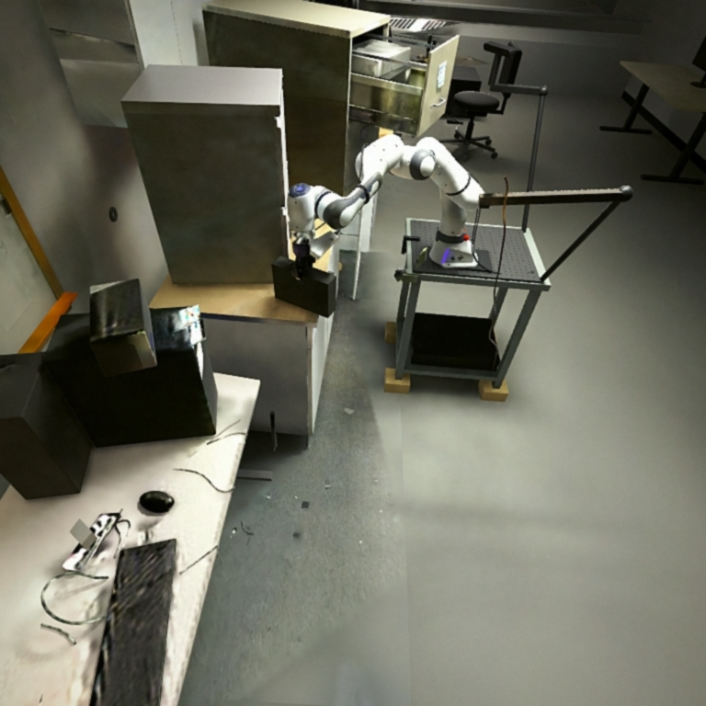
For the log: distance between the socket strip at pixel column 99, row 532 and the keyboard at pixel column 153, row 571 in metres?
The distance from the socket strip at pixel column 99, row 532 to the keyboard at pixel column 153, row 571 is 0.20 m.
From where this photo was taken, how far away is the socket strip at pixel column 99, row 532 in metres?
Seen from the camera, the socket strip at pixel column 99, row 532 lies at a depth of 1.34 m.
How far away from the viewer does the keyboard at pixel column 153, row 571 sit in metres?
The range from the camera to the keyboard at pixel column 153, row 571 is 1.29 m.
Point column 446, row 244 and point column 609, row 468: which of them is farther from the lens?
From the camera's viewpoint, the farther of point column 446, row 244 and point column 609, row 468 is point column 609, row 468.
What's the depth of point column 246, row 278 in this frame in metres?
Measured from the camera, point column 246, row 278 is 1.85 m away.
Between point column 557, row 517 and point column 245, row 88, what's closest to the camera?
From the camera's viewpoint, the closer of point column 557, row 517 and point column 245, row 88 is point column 245, row 88.
